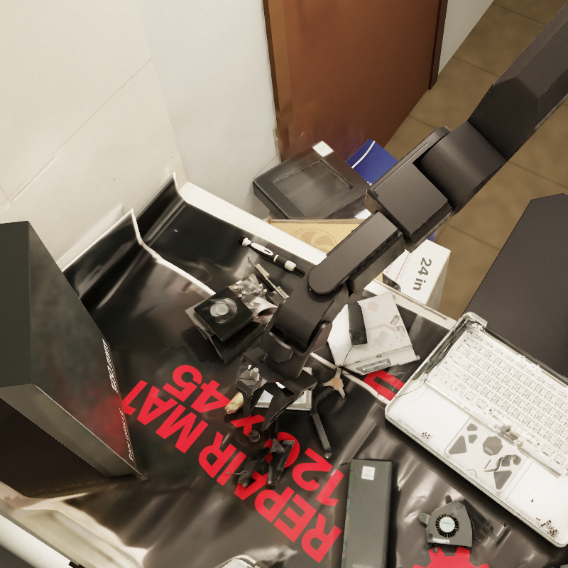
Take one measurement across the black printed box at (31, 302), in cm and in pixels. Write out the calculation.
Physical size: about 30.1 cm
Opposite edges: (9, 222), (71, 450)
Size in the image = sqrt((71 - 9)^2 + (450 - 222)^2) = 236 px
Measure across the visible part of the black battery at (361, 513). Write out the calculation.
Physical size: about 6.2 cm
Opposite edges: (346, 512), (389, 515)
Size in the image = sqrt((389 - 346)^2 + (515 - 512)^2) = 43 px
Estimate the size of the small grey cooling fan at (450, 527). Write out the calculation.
Physical size: about 6.5 cm
Opposite edges: (427, 536), (469, 521)
Size in the image = sqrt((469 - 427)^2 + (536 - 521)^2) = 45 px
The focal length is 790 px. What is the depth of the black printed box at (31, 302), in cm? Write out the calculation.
Depth = focal length * physical size / size in the image = 790 * 30.1 / 236 = 100.8 cm
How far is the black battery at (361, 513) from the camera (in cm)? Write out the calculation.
Depth = focal length * physical size / size in the image = 790 * 6.2 / 43 = 113.9 cm
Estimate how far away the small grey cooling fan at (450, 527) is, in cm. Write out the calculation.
Depth = focal length * physical size / size in the image = 790 * 6.5 / 45 = 114.1 cm
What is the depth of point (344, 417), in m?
1.218
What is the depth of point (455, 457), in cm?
117.7
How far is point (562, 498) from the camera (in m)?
1.149
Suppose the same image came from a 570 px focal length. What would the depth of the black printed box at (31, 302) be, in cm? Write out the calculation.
Depth = focal length * physical size / size in the image = 570 * 30.1 / 236 = 72.7 cm
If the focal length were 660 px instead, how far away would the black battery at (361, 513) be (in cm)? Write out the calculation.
Depth = focal length * physical size / size in the image = 660 * 6.2 / 43 = 95.2 cm
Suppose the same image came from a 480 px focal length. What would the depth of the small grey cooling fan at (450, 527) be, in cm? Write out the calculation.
Depth = focal length * physical size / size in the image = 480 * 6.5 / 45 = 69.3 cm
